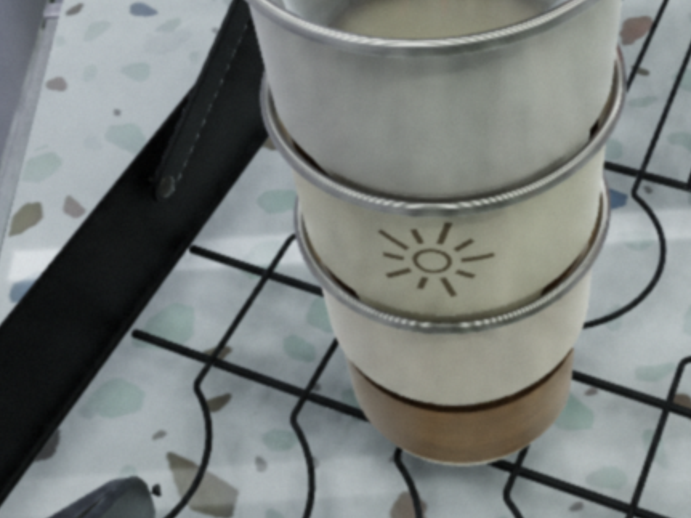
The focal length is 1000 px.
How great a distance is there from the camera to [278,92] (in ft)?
0.644

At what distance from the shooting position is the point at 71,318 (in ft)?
1.011

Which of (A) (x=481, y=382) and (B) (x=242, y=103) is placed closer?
(A) (x=481, y=382)

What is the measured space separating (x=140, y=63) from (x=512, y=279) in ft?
0.954

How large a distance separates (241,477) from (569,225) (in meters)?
0.162

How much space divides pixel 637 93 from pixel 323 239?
0.785 feet

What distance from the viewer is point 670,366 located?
0.334m

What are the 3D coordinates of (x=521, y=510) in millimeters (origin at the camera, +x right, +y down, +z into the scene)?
(56, 80, 309)

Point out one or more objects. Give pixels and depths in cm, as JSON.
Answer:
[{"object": "metal cup", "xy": [460, 366], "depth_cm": 23.9}, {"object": "black dish rack", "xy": [39, 371], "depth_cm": 30.1}]

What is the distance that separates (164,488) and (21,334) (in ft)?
0.243

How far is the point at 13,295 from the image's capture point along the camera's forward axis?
1.263 feet

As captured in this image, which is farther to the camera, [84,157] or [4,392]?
[84,157]

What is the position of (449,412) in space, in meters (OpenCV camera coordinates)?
(0.027, 0.041, 0.260)

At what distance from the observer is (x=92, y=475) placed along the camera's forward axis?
33.5 cm

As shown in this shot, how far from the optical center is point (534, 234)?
0.675 feet

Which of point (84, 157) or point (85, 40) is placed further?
point (85, 40)

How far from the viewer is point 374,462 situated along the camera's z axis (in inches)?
12.80

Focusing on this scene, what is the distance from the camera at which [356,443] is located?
0.330m
